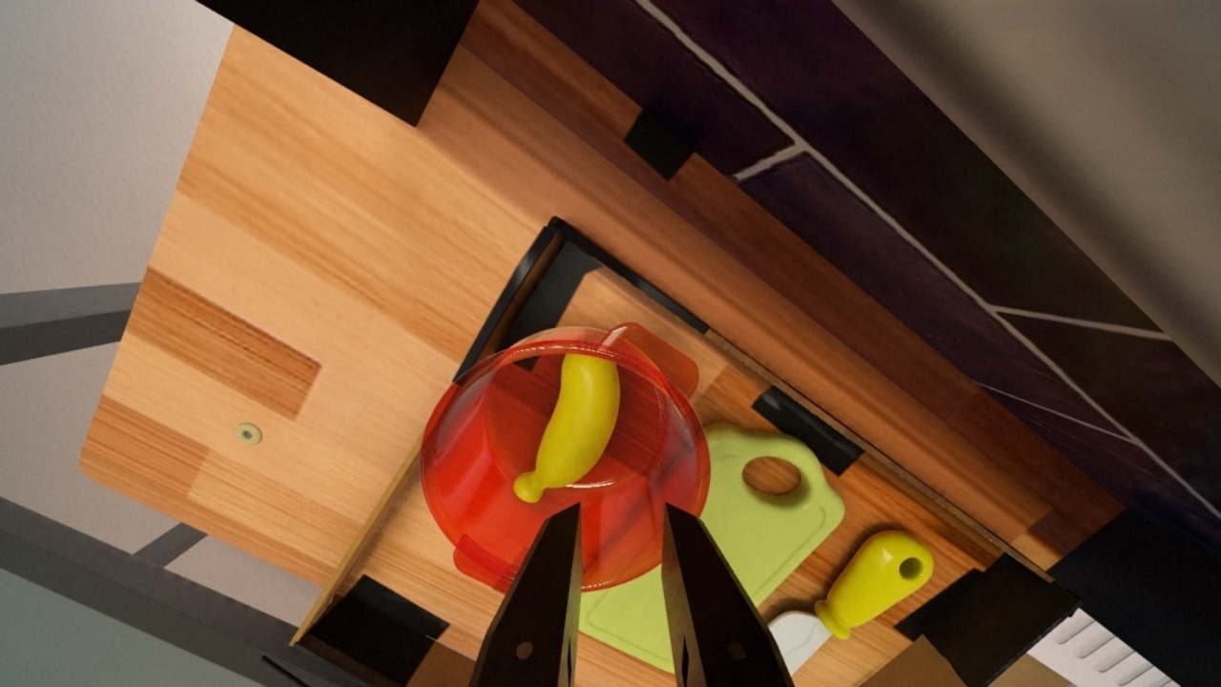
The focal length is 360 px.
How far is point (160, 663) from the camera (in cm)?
17.6
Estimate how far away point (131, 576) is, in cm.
22.4
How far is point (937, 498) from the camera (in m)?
0.144
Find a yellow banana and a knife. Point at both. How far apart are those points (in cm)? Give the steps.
Yellow banana: at (593, 384), depth ≈ 12.4 cm
Knife: at (874, 571), depth ≈ 16.3 cm
Gap in the image plane ≈ 15.4 cm
Depth gap = 16.3 - 12.4 = 3.9 cm
Total distance = √(gap in the image plane² + depth gap²) = √(15.4² + 3.9²) = 15.9 cm
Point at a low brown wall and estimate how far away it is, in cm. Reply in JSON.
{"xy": [901, 472], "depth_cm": 14.0}
